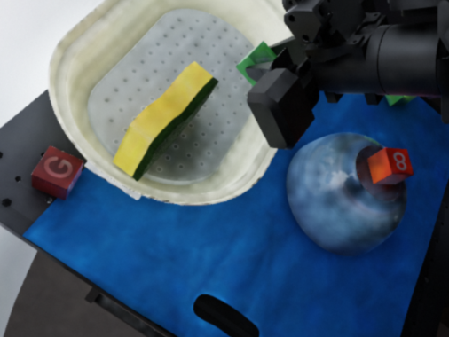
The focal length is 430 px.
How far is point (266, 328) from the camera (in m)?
0.418
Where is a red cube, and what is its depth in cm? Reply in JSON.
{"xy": [59, 184], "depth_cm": 35.4}
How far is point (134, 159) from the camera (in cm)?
37.6
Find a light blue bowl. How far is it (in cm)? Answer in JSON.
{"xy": [330, 186], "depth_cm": 44.8}
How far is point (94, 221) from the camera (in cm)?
38.4
